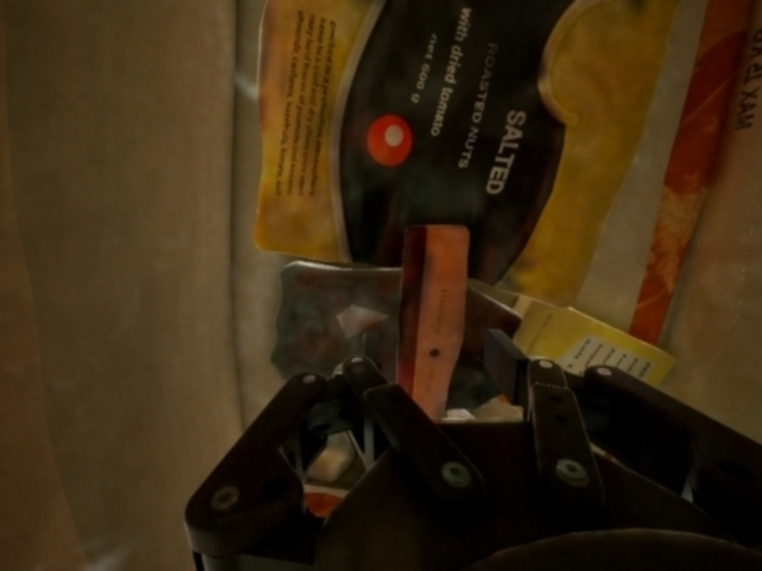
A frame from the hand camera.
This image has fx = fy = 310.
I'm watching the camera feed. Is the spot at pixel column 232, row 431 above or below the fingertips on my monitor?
Below
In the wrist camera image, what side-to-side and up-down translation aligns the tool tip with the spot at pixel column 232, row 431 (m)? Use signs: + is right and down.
-0.153, 0.117
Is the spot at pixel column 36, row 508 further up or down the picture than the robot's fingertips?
Down
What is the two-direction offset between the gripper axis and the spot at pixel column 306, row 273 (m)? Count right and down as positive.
-0.077, -0.027
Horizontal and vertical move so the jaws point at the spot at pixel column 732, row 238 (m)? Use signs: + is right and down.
0.205, -0.051
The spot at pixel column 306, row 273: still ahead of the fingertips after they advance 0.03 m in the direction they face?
Yes
